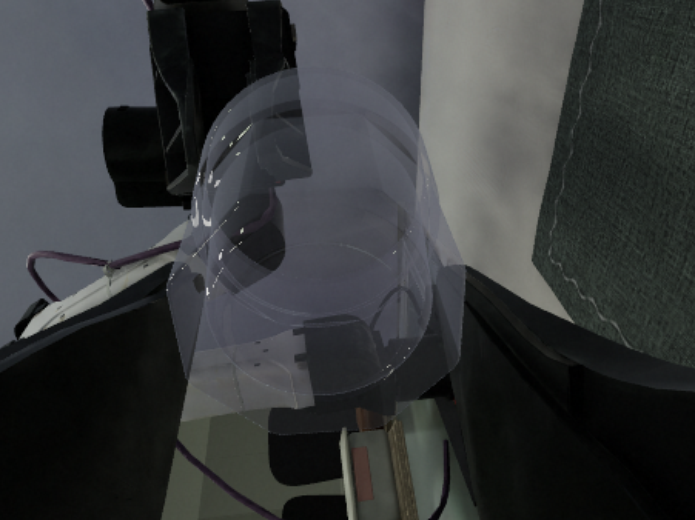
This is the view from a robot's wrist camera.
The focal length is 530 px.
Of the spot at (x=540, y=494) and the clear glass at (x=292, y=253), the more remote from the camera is the clear glass at (x=292, y=253).
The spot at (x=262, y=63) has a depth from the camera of 0.273 m.
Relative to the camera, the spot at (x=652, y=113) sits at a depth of 0.238 m.
